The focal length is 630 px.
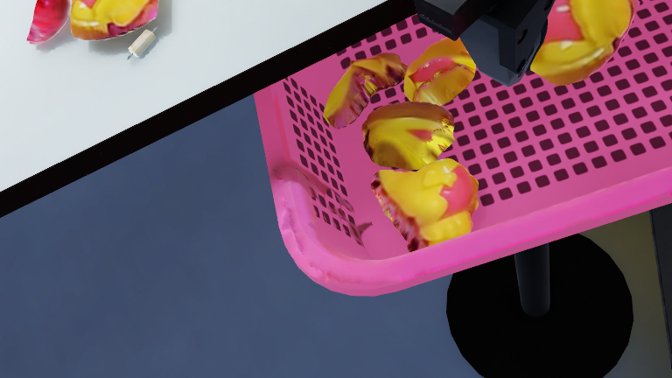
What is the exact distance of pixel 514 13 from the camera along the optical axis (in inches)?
8.16

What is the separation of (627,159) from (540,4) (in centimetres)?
25.0

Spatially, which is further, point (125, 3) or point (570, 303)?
point (570, 303)

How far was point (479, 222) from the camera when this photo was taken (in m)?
0.432

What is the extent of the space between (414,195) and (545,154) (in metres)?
0.098

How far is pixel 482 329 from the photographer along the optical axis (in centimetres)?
92.7

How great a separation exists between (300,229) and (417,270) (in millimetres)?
75

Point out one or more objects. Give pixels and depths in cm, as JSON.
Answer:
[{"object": "yellow curved shell", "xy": [385, 132], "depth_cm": 45.9}, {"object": "pink shell", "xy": [47, 29], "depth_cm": 38.3}, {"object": "small beige cylinder", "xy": [147, 38], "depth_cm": 36.3}]

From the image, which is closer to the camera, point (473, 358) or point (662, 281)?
point (662, 281)

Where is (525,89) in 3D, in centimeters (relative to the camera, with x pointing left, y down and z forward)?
(-14.0, -7.4, 47.0)

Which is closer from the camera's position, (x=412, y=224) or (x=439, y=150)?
(x=412, y=224)

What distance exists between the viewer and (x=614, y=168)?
0.422 m

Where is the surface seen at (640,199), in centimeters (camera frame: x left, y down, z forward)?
(-15.6, 0.6, 32.5)

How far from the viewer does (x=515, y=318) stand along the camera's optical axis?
0.920m

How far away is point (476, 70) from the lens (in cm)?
49.1

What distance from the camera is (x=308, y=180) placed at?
1.354ft

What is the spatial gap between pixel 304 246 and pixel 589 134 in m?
0.217

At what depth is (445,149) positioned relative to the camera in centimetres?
45.5
